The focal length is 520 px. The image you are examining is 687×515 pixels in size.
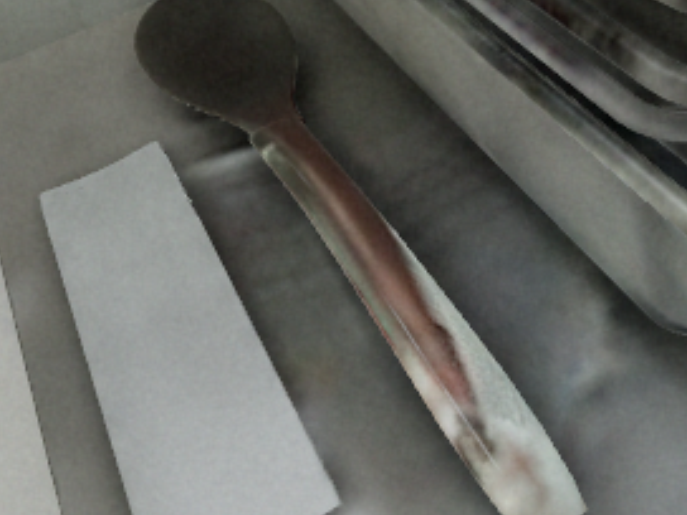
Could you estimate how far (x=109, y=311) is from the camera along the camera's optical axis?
0.627 ft

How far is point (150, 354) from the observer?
178mm

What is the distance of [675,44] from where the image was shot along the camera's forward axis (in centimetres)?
10.3

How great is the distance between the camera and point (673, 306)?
0.125 meters

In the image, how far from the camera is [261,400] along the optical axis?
0.521 feet

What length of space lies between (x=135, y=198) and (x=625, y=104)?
0.598 ft

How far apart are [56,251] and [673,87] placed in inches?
8.12

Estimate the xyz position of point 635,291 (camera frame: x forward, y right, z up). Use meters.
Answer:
(0.142, 0.086, -0.011)

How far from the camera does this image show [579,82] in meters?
0.108

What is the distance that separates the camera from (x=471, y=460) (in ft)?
0.421

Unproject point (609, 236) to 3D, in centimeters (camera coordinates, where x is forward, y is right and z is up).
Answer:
(13.6, 7.3, 0.5)

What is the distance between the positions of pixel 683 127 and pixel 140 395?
0.533ft

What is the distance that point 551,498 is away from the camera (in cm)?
11.9

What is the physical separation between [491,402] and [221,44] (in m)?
0.216

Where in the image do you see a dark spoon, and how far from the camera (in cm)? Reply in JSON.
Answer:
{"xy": [516, 460], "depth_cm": 12.4}
